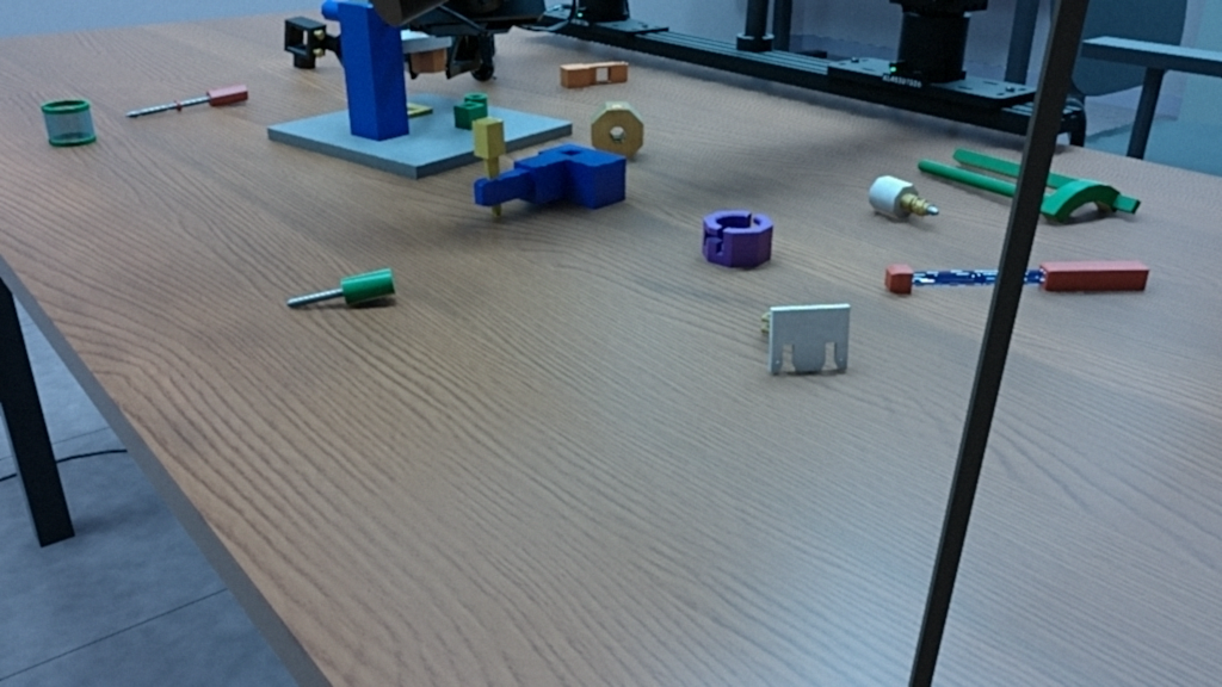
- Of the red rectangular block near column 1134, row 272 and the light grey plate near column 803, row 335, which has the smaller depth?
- the light grey plate
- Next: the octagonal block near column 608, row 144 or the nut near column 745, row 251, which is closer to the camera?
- the nut
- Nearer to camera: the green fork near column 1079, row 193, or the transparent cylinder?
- the green fork
